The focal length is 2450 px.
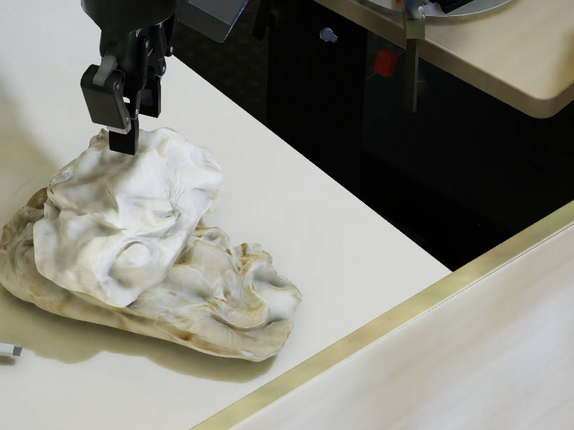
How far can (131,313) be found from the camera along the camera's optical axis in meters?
1.901

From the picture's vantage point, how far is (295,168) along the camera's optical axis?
6.835ft

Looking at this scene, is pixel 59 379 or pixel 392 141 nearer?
pixel 59 379

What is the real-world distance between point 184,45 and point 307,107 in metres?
0.989

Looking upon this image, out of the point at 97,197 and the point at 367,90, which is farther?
the point at 367,90

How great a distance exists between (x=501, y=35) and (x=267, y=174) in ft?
1.122

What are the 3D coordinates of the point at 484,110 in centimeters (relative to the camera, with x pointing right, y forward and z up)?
(24.8, 307.9, 13.2)

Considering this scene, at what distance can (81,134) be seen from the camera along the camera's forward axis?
6.929 feet

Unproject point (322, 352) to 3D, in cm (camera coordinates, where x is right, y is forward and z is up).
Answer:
(2.4, 165.4, -9.3)

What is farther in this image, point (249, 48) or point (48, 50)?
point (249, 48)

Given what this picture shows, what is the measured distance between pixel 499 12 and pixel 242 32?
1.236 meters

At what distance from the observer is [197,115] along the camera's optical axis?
2.135m

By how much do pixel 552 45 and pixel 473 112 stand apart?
30.76 inches

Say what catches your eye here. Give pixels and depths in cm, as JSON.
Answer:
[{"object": "cable", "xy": [9, 351], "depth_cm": 189.3}, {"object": "white clothes", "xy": [94, 228], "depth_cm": 189.2}]

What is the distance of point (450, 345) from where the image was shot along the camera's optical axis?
173.0 centimetres

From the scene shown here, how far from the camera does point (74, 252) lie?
6.174ft

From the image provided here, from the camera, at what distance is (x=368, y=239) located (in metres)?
2.018

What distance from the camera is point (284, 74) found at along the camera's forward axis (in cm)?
254.1
